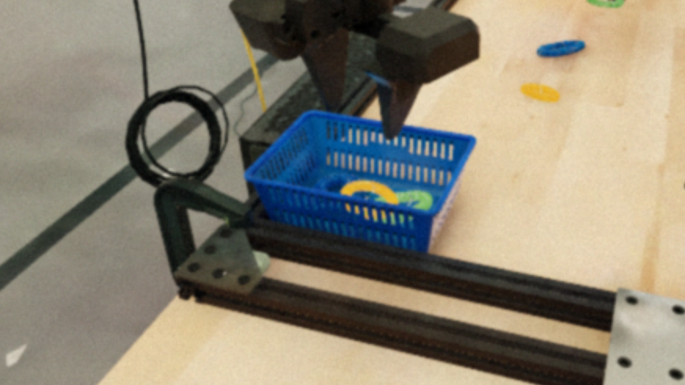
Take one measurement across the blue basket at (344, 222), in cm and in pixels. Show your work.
Actual size: about 15.7 cm
Opposite edges: (262, 155), (457, 195)
Size in the image = sqrt((457 - 262)^2 + (195 - 155)^2) = 199 px
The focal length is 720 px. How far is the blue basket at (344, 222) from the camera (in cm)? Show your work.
Depth = focal length * actual size / size in the image = 720 * 15.7 / 199 = 56.8 cm
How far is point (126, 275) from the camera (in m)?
1.77
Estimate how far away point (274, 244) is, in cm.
53.6
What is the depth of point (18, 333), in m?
1.61
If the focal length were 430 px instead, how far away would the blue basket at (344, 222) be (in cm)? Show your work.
Depth = focal length * actual size / size in the image = 430 * 15.7 / 199 = 33.9 cm
